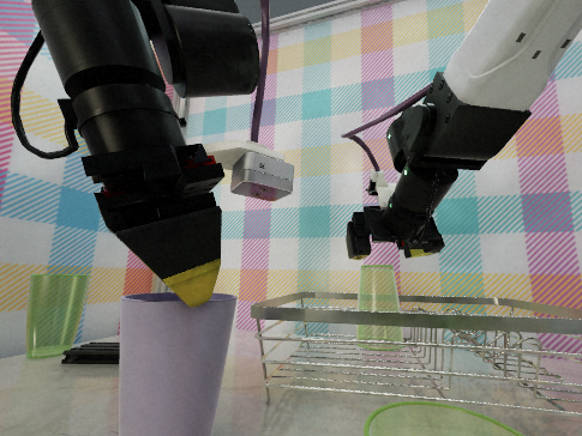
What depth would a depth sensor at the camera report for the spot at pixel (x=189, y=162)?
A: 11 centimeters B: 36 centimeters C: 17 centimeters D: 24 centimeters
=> C
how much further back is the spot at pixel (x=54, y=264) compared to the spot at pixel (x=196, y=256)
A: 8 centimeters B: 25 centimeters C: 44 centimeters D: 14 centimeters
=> C
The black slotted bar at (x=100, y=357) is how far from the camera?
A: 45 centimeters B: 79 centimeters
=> A
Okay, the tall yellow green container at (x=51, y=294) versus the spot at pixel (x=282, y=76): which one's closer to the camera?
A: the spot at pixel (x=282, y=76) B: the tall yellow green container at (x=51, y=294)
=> B
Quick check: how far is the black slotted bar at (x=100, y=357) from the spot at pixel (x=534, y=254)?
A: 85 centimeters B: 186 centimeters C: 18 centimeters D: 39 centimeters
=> A
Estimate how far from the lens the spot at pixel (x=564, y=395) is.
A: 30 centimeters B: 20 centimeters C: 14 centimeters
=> A
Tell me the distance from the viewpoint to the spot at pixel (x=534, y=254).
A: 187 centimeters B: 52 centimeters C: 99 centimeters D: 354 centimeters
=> B
